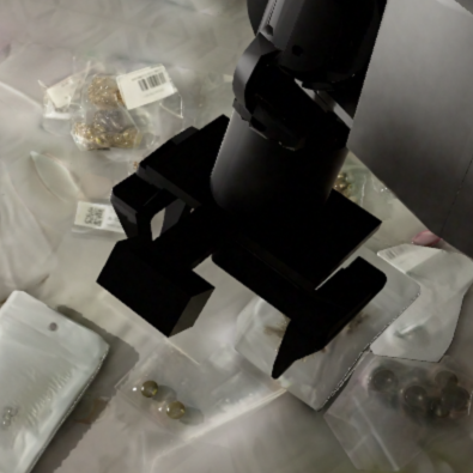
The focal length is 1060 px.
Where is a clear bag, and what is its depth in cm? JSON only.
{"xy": [174, 383], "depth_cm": 64.6}
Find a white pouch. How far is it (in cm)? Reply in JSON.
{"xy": [29, 364], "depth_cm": 65.3}
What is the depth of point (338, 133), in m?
0.458
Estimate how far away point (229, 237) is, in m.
0.478
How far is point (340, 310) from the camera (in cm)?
50.3
